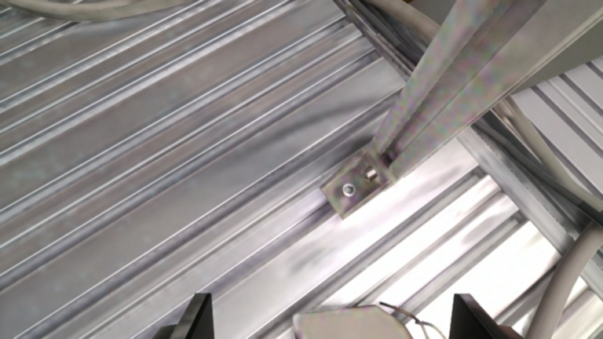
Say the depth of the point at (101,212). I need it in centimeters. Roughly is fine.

21 cm

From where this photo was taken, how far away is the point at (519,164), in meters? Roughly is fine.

0.23 m

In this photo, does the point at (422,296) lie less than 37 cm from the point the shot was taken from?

Yes

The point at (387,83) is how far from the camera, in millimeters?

249 mm

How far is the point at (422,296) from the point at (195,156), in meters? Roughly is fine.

0.18 m

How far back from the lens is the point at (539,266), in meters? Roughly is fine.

0.21 m

